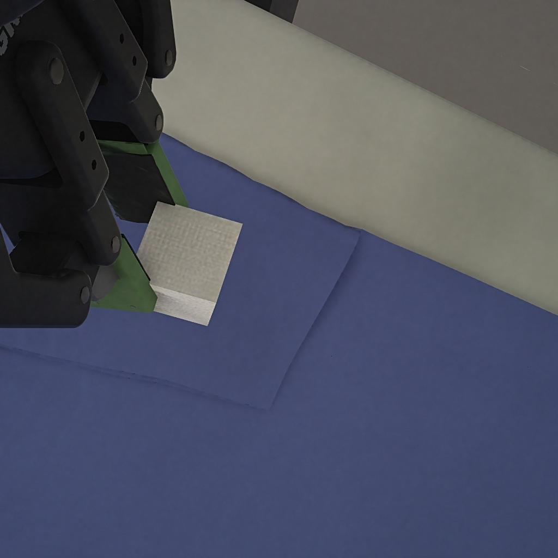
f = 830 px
the small white block @ 177,234 depth (from camera):
25.8cm.
depth at the surface at 167,362:
37.0cm.
depth to the surface at 185,526:
34.4cm.
Euclidean distance the small white block @ 177,234 to the surface at 33,470:
14.4cm.
the surface at 33,470 depth:
34.2cm.
range delta the surface at 105,498 minus the surface at 61,256:
13.7cm.
d(the surface at 185,526, the surface at 138,332):
8.8cm.
